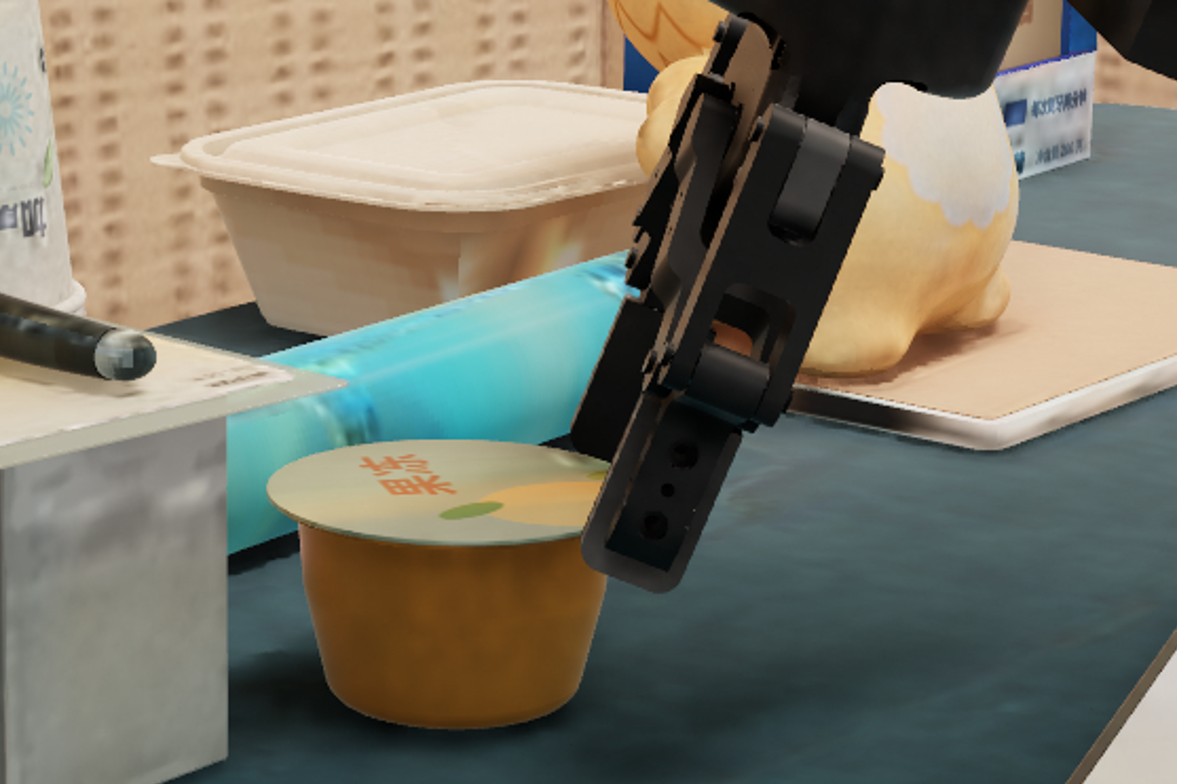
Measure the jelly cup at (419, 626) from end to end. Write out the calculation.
Physical size ≈ 6.0 cm
Opposite edges: (312, 621), (593, 636)
Size in pixels = √((593 - 312)² + (636 - 621)²) = 281 px
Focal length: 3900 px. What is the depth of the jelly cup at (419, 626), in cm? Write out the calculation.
Distance from the camera = focal length · physical size / size in pixels = 3900 · 6.0 / 281 = 83.3 cm
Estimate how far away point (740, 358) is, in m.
0.767
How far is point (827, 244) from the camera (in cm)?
76.2
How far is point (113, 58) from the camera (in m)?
1.648
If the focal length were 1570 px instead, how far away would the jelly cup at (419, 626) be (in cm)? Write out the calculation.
Distance from the camera = focal length · physical size / size in pixels = 1570 · 6.0 / 281 = 33.5 cm
